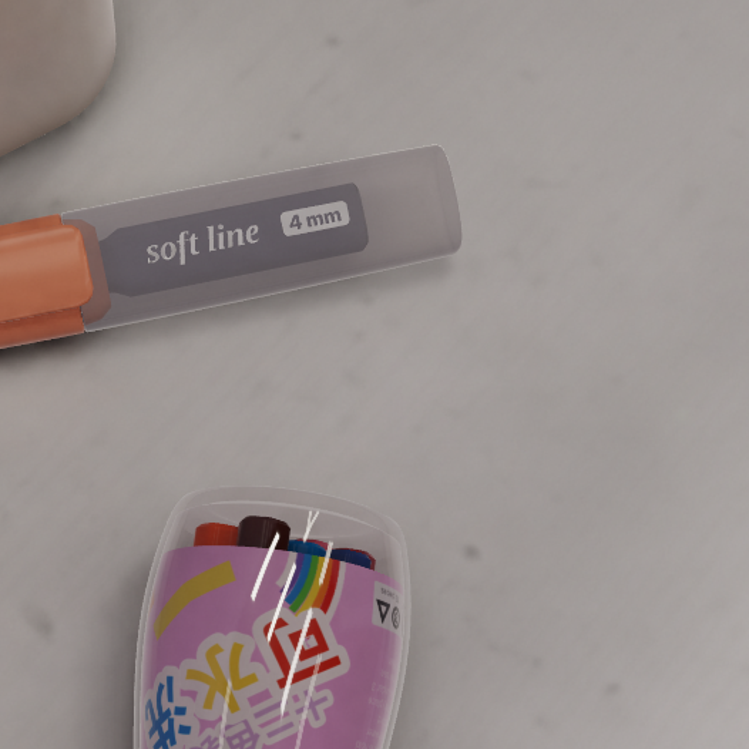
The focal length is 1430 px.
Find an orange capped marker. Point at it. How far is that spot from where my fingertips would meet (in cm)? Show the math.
Where the fingertips would meet: at (78, 712), depth ≈ 14.1 cm
Orange capped marker: at (358, 195), depth ≈ 29.4 cm
Forward = object depth - fingertip depth = 29.4 - 14.1 = 15.3 cm
Right of the fingertips ≈ 4.3 cm
Down from the fingertips ≈ -8.8 cm
Distance = √(forward² + right² + down²) = √(15.3² + 4.3² + (-8.8)²) = 18.2 cm
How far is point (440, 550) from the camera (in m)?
0.295
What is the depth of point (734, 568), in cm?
29.4
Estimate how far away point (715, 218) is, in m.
0.313
